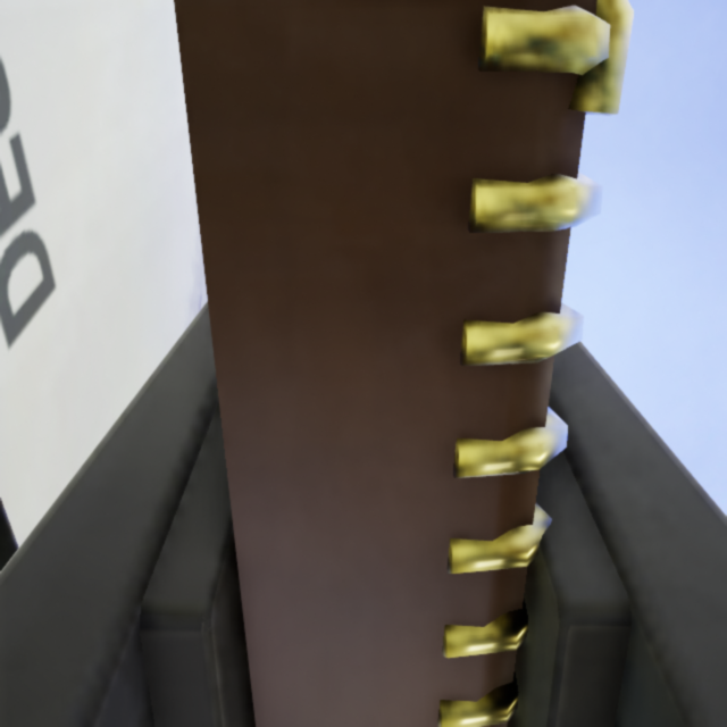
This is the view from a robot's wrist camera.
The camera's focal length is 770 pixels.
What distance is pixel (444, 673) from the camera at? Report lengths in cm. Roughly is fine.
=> Approximately 4 cm.
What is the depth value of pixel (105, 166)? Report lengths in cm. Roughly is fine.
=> Approximately 18 cm.
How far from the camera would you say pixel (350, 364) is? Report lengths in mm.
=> Approximately 31 mm.
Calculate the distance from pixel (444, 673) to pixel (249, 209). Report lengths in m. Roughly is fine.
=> Approximately 0.03 m.
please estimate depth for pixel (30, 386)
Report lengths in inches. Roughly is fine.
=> Approximately 5 in.
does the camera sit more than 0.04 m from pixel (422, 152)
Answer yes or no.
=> No.
